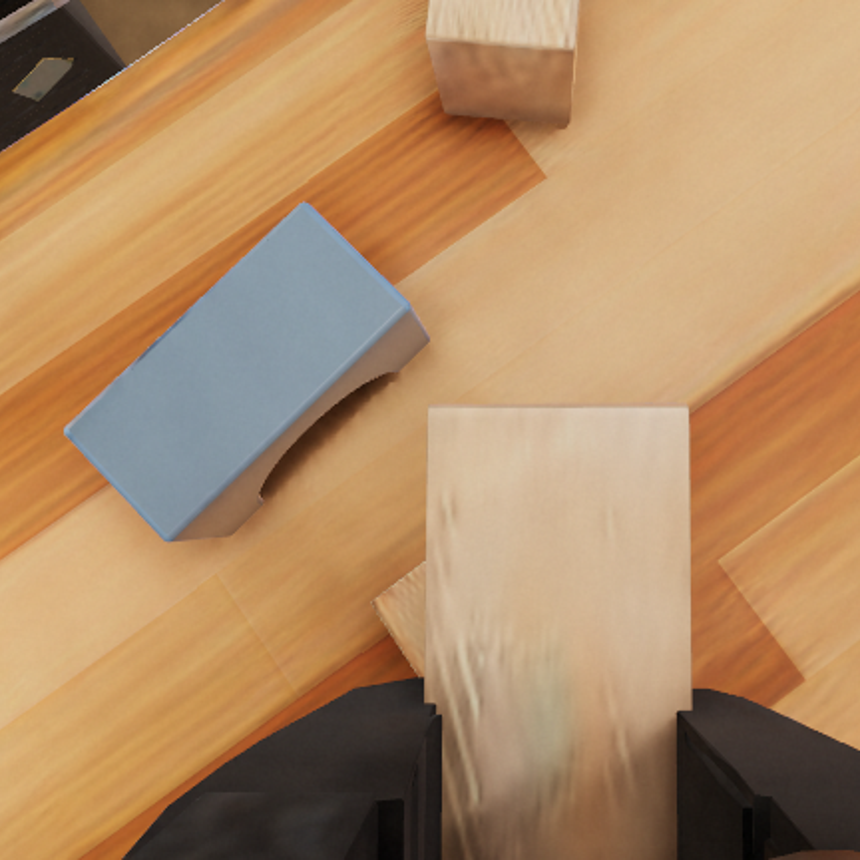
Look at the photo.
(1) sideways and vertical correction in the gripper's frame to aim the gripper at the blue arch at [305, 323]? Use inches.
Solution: left 1.7 inches; up 2.6 inches
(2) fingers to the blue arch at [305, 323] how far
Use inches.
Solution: 3.6 inches
